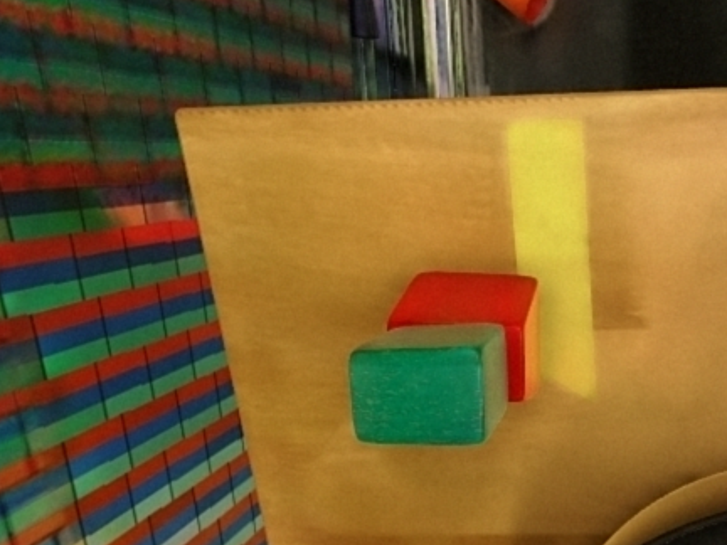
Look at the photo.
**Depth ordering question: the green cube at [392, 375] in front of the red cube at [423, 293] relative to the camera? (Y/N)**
Y

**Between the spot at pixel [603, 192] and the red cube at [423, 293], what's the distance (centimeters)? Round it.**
The straight-line distance between the spot at pixel [603, 192] and the red cube at [423, 293] is 6 centimeters.

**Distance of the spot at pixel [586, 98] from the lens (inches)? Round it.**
From where the picture was taken, the spot at pixel [586, 98] is about 8 inches away.

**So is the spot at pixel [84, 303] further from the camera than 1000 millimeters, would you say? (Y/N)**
N

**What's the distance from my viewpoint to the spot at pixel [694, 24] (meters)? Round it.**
The spot at pixel [694, 24] appears at a camera distance of 0.83 meters.

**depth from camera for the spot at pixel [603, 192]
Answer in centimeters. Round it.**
From the viewpoint of this photo, the spot at pixel [603, 192] is 21 centimeters away.

